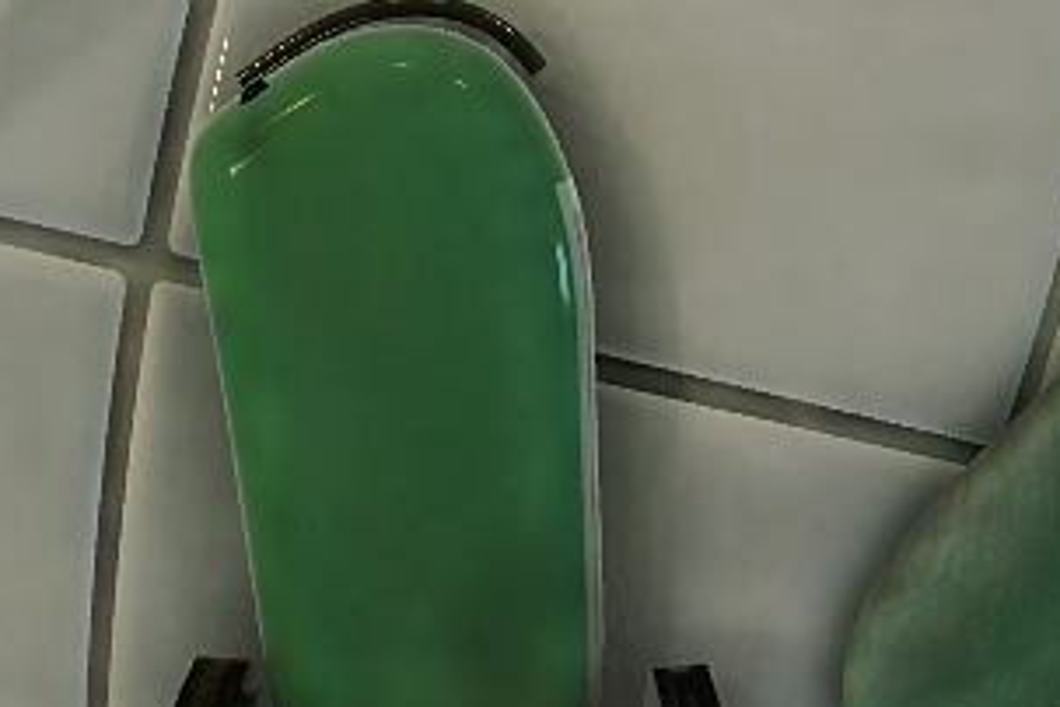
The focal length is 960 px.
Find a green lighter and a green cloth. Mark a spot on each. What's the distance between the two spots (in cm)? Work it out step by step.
Green lighter: at (386, 463), depth: about 8.8 cm
Green cloth: at (1012, 656), depth: about 11.3 cm
Difference across the image: about 8.8 cm
Depth difference = 11.3 - 8.8 = 2.5 cm
Straight-line distance = sqrt(difference across the image^2 + depth difference^2) = sqrt(8.8^2 + 2.5^2) = 9.1 cm
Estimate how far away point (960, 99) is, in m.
0.103
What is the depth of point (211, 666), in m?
0.101
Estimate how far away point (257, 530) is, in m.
0.091
